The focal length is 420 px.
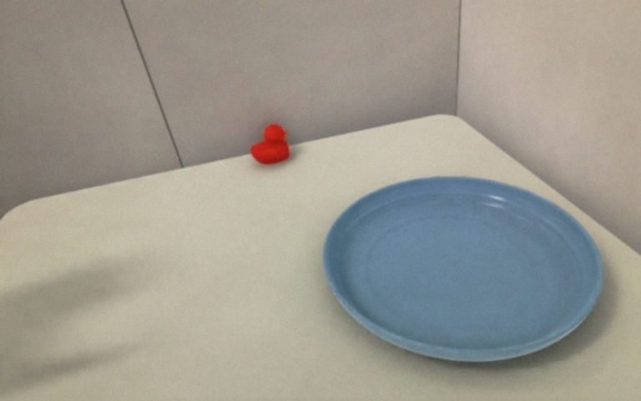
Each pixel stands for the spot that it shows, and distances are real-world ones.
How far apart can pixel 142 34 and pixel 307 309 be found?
0.37 m

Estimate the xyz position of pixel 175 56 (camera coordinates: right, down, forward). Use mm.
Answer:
(-171, -170, 493)

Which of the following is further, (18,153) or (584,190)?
(18,153)

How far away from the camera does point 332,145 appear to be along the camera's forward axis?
0.55 metres

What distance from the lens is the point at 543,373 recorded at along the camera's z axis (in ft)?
0.82

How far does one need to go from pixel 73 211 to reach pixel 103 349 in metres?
0.25

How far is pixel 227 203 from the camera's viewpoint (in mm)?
466

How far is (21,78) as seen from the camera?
0.48 meters

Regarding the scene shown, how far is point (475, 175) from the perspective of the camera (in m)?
0.44

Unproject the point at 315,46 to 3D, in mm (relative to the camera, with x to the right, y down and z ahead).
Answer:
(-7, -193, 523)

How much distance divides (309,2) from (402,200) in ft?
0.89

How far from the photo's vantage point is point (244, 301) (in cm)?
33.7

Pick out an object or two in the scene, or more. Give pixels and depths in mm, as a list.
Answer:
- red duck (273, 135): 517 mm
- blue plate (416, 234): 369 mm

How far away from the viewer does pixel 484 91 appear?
521 millimetres

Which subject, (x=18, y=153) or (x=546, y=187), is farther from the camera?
(x=18, y=153)

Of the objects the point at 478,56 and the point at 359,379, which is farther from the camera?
the point at 478,56

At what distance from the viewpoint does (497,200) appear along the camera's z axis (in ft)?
1.23

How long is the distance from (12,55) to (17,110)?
0.213ft
